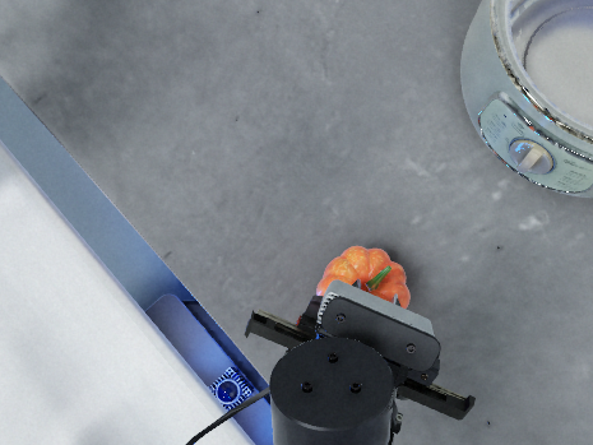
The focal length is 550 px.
pixel [33, 78] depth beyond the pale green pot located at [563, 88] - 116 millimeters.
pixel [212, 370] depth beyond pixel [208, 0] - 505 millimeters.
dist the pale green pot located at [563, 88] to pixel [245, 140] - 315 millimeters.
measured depth of pixel [457, 175] - 542 millimeters.
